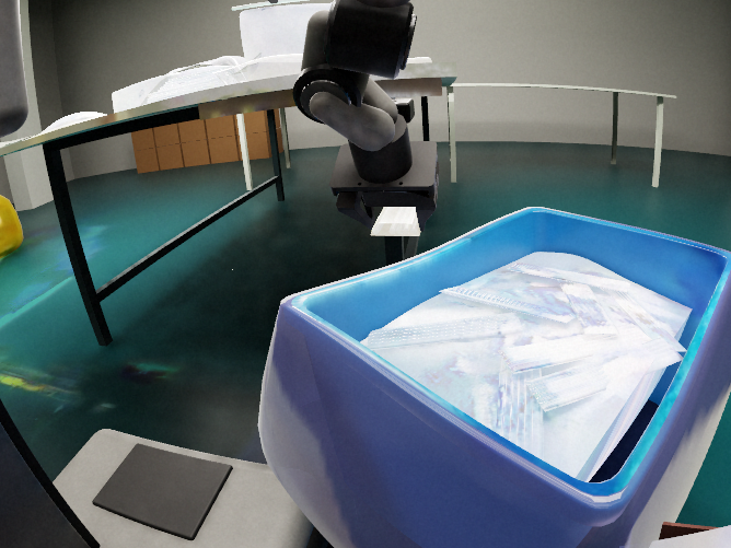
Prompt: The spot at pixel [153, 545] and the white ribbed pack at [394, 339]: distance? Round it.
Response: Estimated: 46 centimeters.

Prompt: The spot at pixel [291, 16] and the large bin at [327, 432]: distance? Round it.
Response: Estimated: 70 centimeters.

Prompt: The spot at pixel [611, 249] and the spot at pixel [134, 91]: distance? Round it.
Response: Estimated: 136 centimeters.

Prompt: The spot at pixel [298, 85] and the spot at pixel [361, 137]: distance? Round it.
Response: Estimated: 7 centimeters.

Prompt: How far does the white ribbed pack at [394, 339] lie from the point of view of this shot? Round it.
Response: The depth is 61 centimeters.

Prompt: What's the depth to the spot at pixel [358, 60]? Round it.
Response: Looks like 29 centimeters.

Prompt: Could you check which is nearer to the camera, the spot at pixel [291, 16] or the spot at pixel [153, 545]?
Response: That's the spot at pixel [153, 545].

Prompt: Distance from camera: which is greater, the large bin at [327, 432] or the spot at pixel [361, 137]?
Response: The large bin at [327, 432], I'd say.

